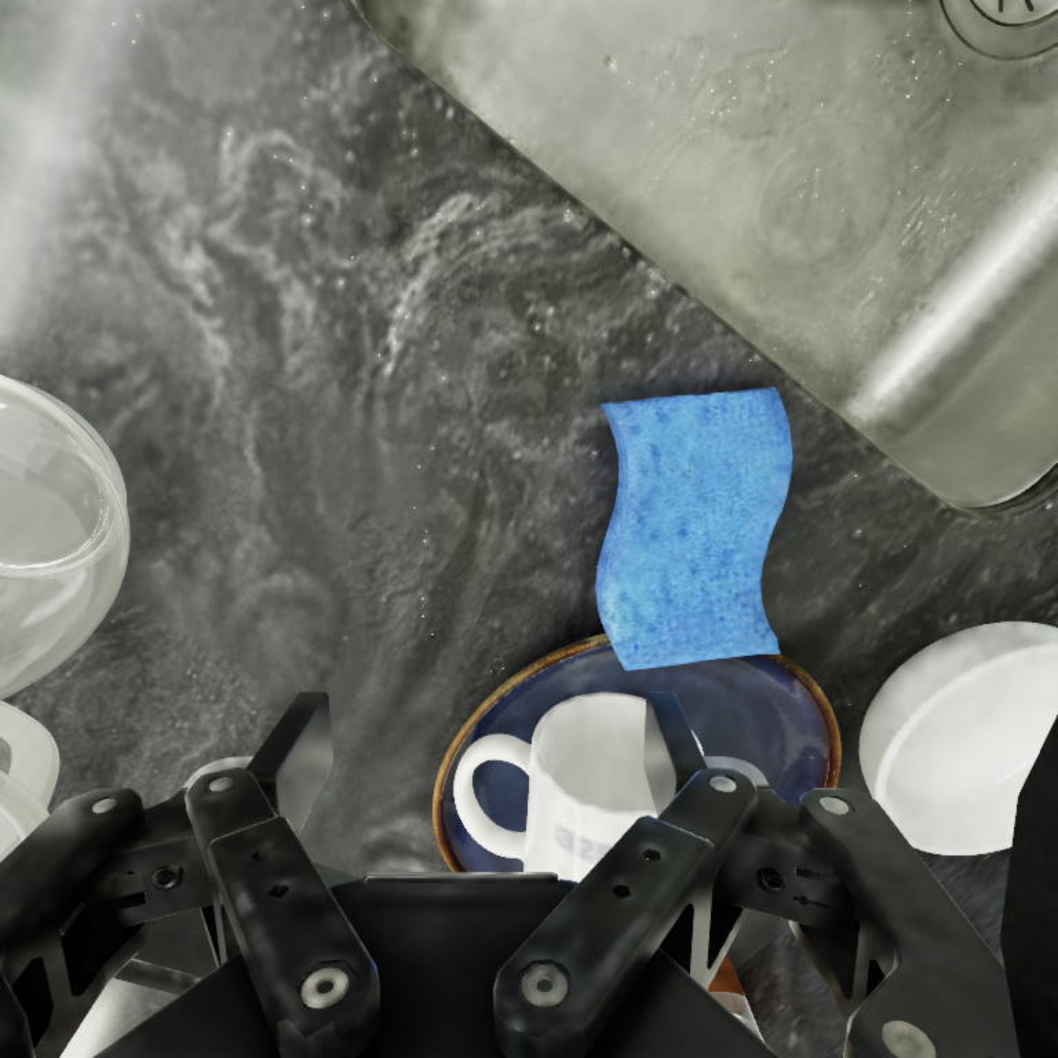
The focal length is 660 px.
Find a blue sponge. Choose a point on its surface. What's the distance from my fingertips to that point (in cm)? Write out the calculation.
Where the fingertips would meet: pixel (489, 708), depth ≈ 17.8 cm
Blue sponge: pixel (672, 554), depth ≈ 27.2 cm
Ahead = object depth - fingertip depth = 27.2 - 17.8 = 9.4 cm
Right of the fingertips ≈ 7.0 cm
Down from the fingertips ≈ -3.8 cm
Distance = sqrt(ahead^2 + right^2 + down^2) = sqrt(9.4^2 + 7.0^2 + (-3.8)^2) = 12.3 cm
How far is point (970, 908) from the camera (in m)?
0.371
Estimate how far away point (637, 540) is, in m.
0.270
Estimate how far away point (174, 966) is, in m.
0.430
